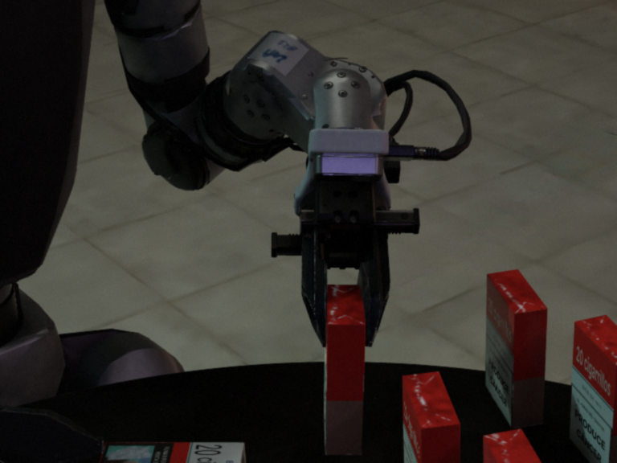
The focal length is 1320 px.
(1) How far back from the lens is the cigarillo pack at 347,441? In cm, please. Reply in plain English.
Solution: It's roughly 81.3cm from the lens.
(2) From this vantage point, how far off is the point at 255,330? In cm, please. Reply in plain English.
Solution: The point at 255,330 sits about 239.3cm away.
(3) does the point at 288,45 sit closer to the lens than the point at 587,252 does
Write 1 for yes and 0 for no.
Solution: 1
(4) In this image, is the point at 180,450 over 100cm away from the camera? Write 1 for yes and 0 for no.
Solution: 0
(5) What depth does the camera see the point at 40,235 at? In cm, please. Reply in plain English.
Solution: The depth is 95.6cm.
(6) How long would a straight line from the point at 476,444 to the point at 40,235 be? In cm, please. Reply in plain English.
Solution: ~34.5cm
